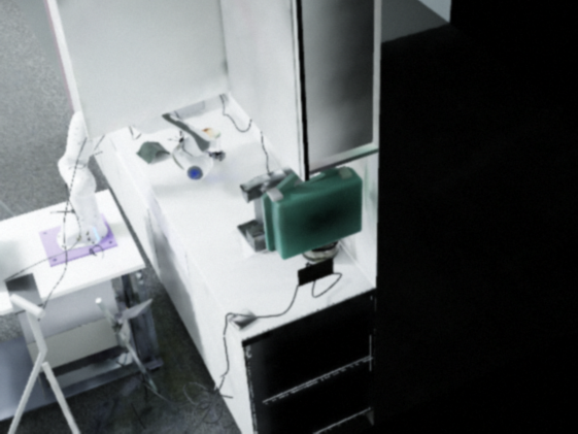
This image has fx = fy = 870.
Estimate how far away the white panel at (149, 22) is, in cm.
309.9
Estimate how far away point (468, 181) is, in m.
5.375
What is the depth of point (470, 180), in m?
5.382
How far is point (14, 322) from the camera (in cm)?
453.5
